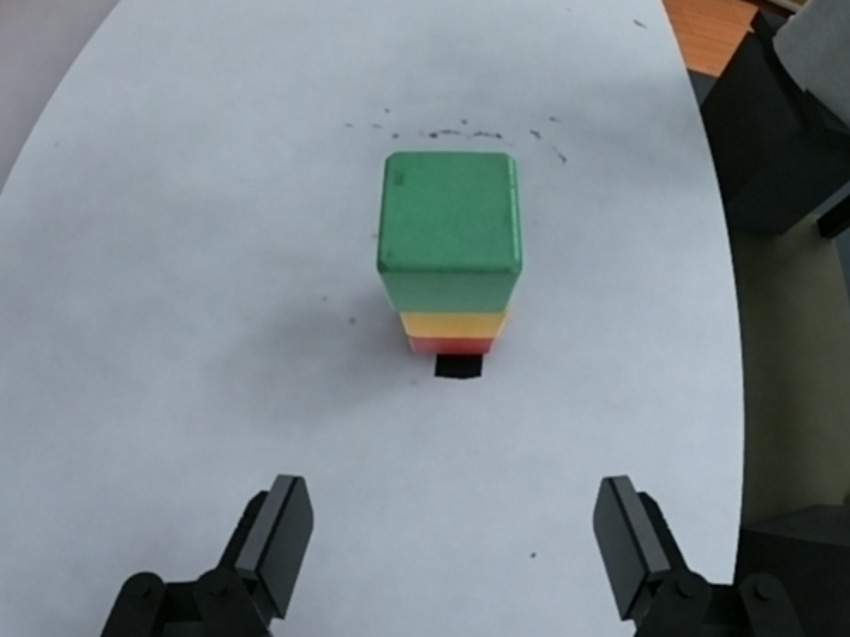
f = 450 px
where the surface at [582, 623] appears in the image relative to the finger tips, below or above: below
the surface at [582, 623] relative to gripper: 8.0 centimetres right, then 17.1 centimetres down, then 4.5 centimetres forward
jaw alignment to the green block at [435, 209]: 0.6 centimetres left, then 7.4 centimetres up
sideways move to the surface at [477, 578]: 1.4 centimetres right
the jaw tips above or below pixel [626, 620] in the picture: above
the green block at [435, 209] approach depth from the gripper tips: 5.1 centimetres
